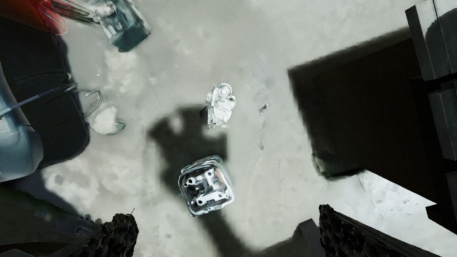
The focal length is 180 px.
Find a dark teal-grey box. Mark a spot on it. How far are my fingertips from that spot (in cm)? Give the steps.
Where the fingertips would meet: at (227, 220), depth ≈ 9.0 cm
Dark teal-grey box: at (118, 22), depth ≈ 40.8 cm
Ahead = object depth - fingertip depth = 40.8 - 9.0 = 31.8 cm
Right of the fingertips ≈ -25.2 cm
Down from the fingertips ≈ -28.9 cm
Straight-line distance = √(ahead² + right² + down²) = √(31.8² + (-25.2)² + (-28.9)²) = 49.8 cm
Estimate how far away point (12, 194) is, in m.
0.55
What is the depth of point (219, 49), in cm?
47.1
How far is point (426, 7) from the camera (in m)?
0.16
